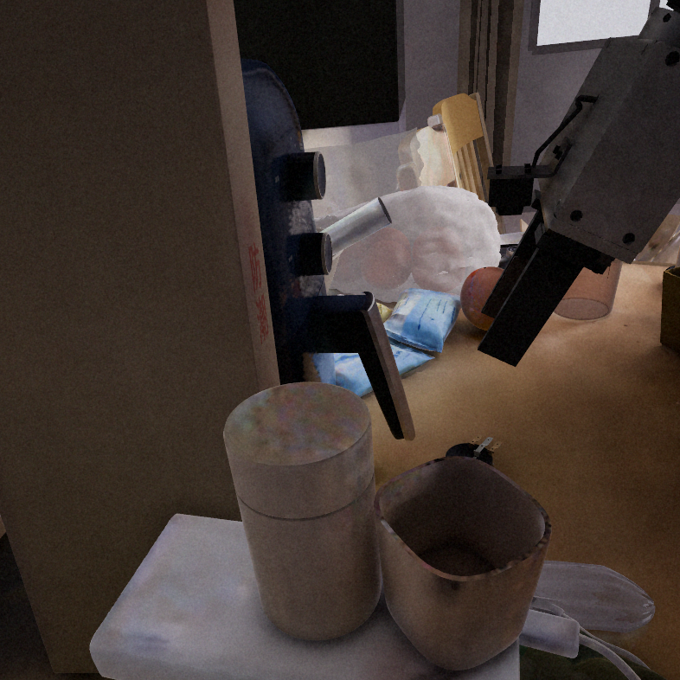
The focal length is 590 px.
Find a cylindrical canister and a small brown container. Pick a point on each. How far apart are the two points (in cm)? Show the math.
Cylindrical canister: at (311, 580), depth ~ 18.7 cm
Small brown container: at (443, 567), depth ~ 21.8 cm
Offset across the image ~ 4.9 cm
Depth offset = 21.8 - 18.7 = 3.1 cm
Distance = sqrt(offset across the image**2 + depth offset**2) = sqrt(4.9**2 + 3.1**2) = 5.8 cm
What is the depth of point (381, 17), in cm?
180.8
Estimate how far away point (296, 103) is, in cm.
197.6
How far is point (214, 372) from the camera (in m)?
0.269
